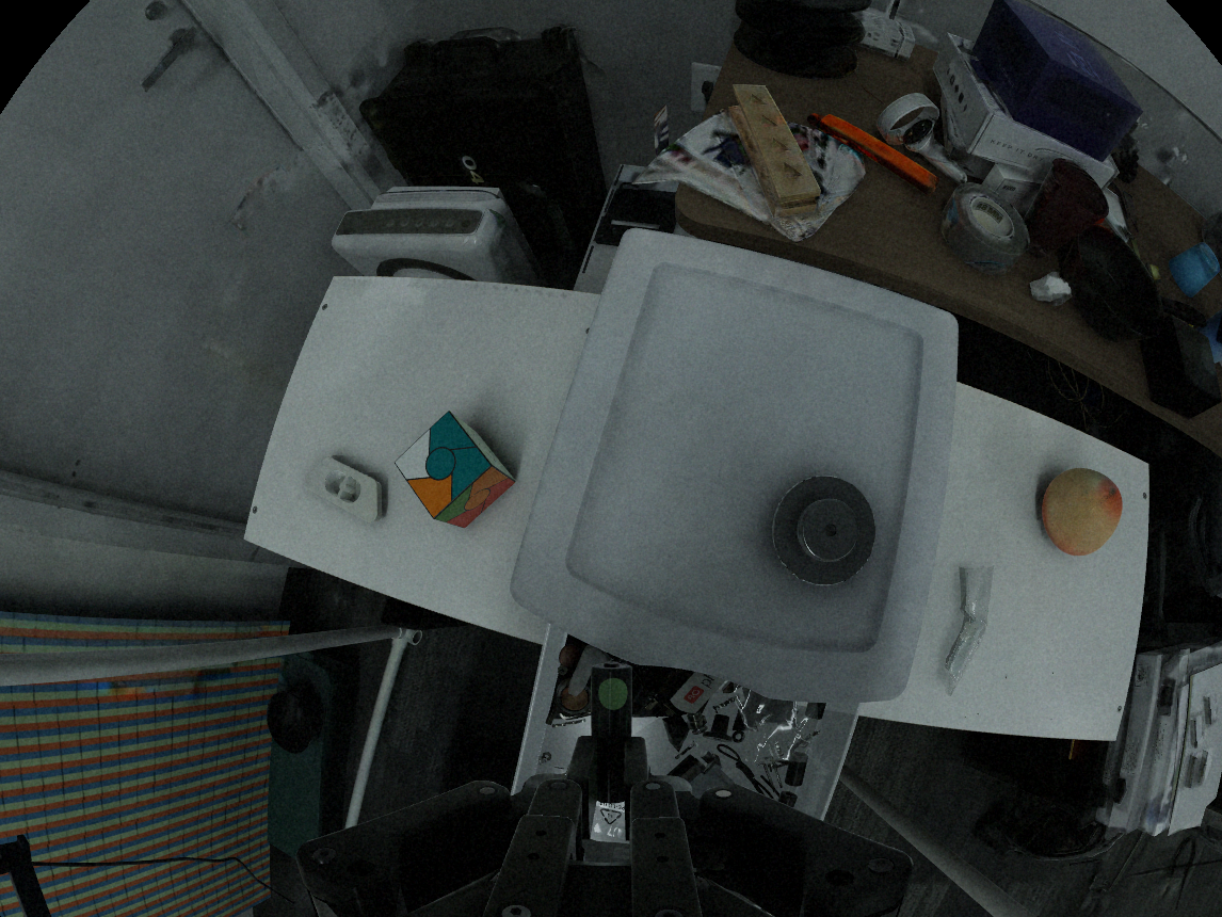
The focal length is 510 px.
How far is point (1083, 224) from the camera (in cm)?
36.1
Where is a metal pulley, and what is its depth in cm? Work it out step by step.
Position in the image: (836, 548)
Endpoints: (823, 475), (823, 585)
Span in the image = 585 - 475 = 110 px
Real span ≈ 4.3 cm
Depth = focal length × real span / span in the image = 510 × 4.3 / 110 = 19.9 cm
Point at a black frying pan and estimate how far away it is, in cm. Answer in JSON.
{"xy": [1125, 304], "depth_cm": 44.3}
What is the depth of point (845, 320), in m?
0.22
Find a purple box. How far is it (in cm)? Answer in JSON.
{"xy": [1032, 107], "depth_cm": 31.6}
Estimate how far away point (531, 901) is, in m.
0.07
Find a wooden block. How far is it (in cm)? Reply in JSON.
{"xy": [793, 183], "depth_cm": 45.6}
